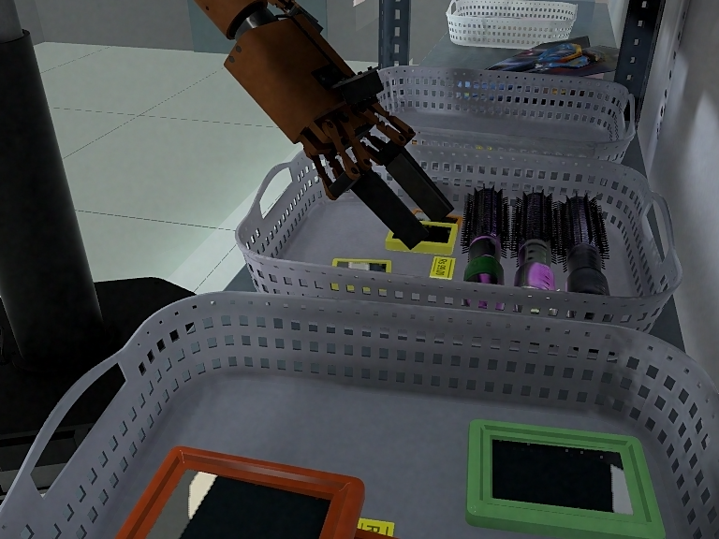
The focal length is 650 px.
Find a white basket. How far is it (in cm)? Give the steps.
Pixel: (560, 33)
Endpoints: (447, 21), (571, 26)
Span in pixels = √((571 - 447)² + (26 - 21)²) = 124 px
Real span ≈ 25.7 cm
Distance from the camera = focal length · real span / span in pixels = 650 · 25.7 / 124 = 134.7 cm
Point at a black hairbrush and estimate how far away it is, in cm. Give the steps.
Pixel: (484, 239)
Endpoints: (461, 231), (510, 236)
Span in pixels = √((510 - 461)² + (236 - 231)²) = 49 px
Real span ≈ 4.5 cm
Distance from the camera = focal length · real span / span in pixels = 650 · 4.5 / 49 = 59.7 cm
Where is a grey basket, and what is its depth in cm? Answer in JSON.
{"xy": [404, 453], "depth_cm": 41.0}
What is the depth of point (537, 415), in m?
0.44
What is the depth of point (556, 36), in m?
1.35
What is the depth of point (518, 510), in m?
0.36
